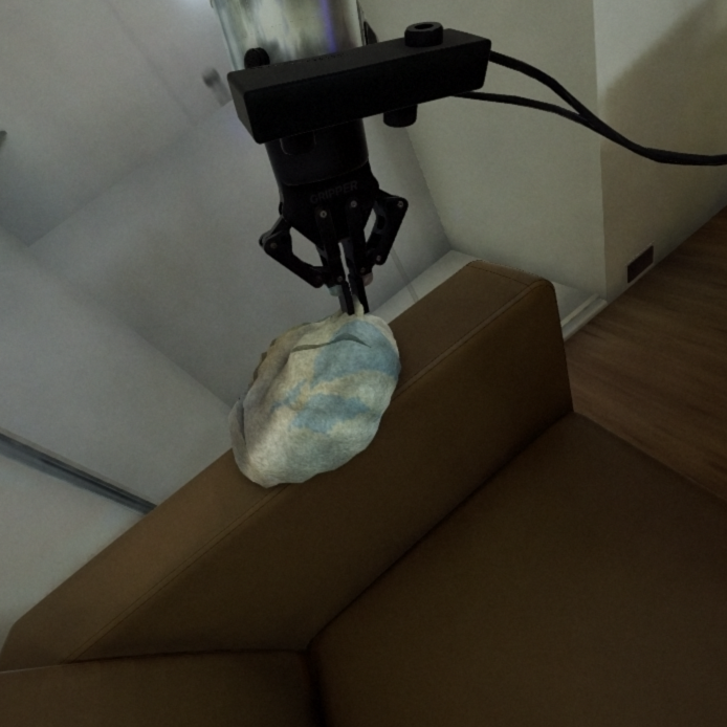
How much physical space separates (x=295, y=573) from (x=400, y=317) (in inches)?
12.45

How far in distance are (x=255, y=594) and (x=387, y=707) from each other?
184mm

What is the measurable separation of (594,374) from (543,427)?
0.645 meters

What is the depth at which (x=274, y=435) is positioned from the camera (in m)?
0.299

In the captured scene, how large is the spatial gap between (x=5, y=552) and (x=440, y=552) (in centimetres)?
59.1

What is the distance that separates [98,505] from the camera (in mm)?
645

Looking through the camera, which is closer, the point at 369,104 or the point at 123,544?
the point at 369,104

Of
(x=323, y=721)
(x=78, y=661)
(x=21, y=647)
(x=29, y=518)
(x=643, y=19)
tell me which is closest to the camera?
(x=78, y=661)

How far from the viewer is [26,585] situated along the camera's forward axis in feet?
1.534

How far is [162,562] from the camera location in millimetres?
331

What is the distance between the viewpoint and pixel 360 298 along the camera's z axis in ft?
1.046

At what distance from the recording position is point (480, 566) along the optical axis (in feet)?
1.376

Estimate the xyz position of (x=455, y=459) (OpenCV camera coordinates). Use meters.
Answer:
(0.112, 0.117, 0.432)

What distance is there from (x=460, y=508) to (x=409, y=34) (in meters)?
0.492

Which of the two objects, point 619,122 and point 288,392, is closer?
point 288,392

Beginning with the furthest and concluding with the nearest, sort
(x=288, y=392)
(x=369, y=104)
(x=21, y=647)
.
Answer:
(x=21, y=647) → (x=288, y=392) → (x=369, y=104)

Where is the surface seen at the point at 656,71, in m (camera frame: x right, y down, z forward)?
(0.657, -0.658, 0.763)

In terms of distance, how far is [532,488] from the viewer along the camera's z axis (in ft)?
1.469

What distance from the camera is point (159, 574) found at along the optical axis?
0.324m

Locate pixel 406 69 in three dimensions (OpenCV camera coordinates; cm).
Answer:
(2.1, -14.4, 16.2)

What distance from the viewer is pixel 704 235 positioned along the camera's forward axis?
3.665ft

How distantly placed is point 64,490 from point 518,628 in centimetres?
72.9

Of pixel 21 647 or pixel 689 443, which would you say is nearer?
pixel 21 647
